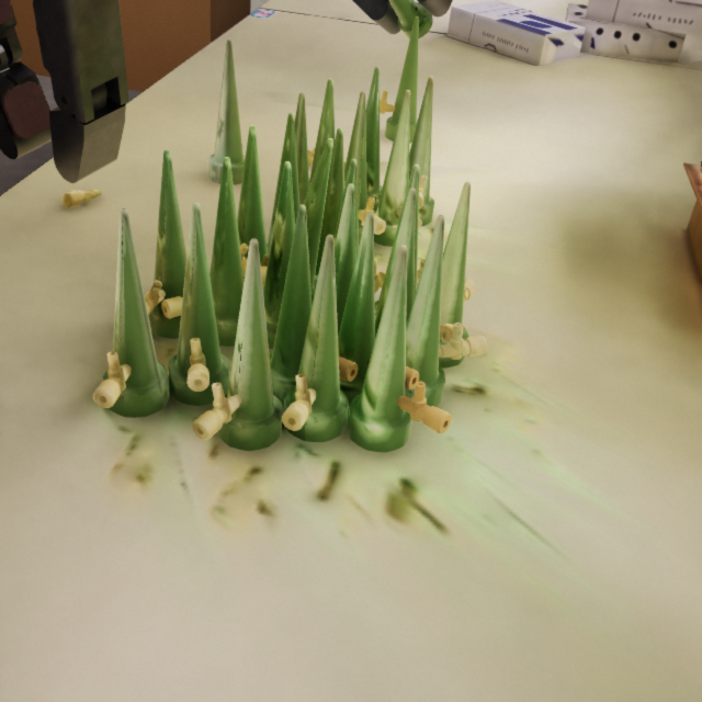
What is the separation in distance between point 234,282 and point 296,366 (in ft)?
0.204

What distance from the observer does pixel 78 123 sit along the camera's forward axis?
0.482 meters

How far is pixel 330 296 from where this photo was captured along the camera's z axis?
1.180 feet

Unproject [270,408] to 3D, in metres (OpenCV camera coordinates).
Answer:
(-0.037, 0.026, 0.382)

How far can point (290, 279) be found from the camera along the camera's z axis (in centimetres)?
38.5

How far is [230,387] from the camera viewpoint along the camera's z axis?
0.376 meters

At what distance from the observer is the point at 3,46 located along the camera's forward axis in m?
0.526

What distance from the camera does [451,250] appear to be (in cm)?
42.2

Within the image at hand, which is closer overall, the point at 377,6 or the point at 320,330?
the point at 320,330

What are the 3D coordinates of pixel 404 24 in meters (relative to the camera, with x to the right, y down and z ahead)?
(0.049, -0.300, 0.774)

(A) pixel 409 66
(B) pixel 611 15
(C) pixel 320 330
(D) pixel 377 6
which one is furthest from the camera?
(B) pixel 611 15

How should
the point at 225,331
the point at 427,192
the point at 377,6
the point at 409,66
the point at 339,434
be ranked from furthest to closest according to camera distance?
the point at 377,6 → the point at 409,66 → the point at 427,192 → the point at 225,331 → the point at 339,434

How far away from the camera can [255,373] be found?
1.204 feet

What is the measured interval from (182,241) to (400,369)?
139mm

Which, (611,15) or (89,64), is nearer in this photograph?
(89,64)

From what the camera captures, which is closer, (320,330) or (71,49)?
(320,330)

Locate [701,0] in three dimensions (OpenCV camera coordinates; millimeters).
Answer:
(404, -404, 969)

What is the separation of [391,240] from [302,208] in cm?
19.6

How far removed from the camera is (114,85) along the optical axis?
487 mm

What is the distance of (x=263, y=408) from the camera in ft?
1.241

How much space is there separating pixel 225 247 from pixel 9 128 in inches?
7.94

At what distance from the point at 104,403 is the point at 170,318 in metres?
0.089

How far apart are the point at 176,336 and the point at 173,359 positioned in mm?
40
